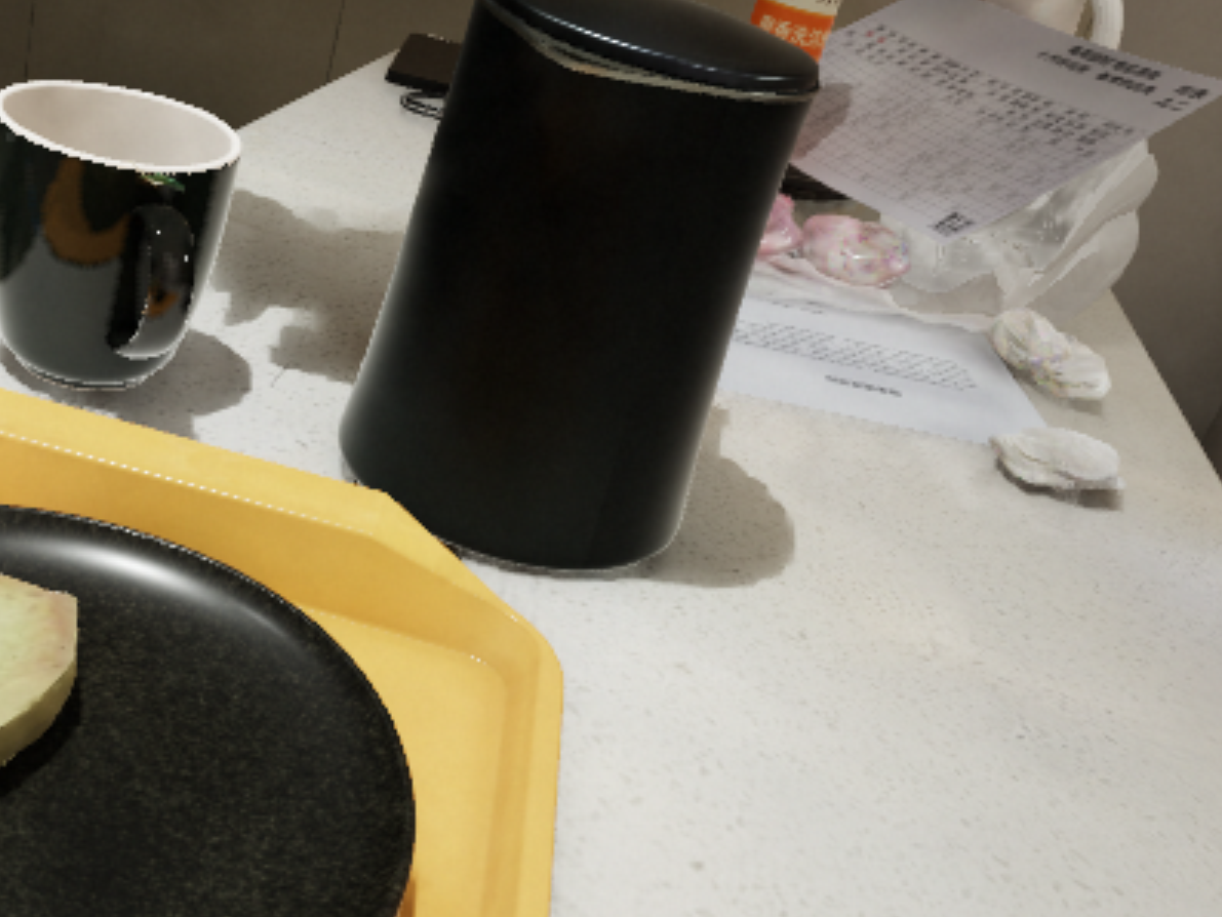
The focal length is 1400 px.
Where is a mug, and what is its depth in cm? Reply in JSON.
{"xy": [146, 170], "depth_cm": 48.1}
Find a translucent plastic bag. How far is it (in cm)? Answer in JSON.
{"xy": [1057, 250], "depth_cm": 80.9}
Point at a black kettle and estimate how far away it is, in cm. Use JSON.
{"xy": [687, 127], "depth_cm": 42.9}
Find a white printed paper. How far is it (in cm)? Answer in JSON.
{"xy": [992, 140], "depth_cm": 90.9}
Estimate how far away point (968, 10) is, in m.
1.041
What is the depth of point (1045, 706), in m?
0.496
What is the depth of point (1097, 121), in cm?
87.5
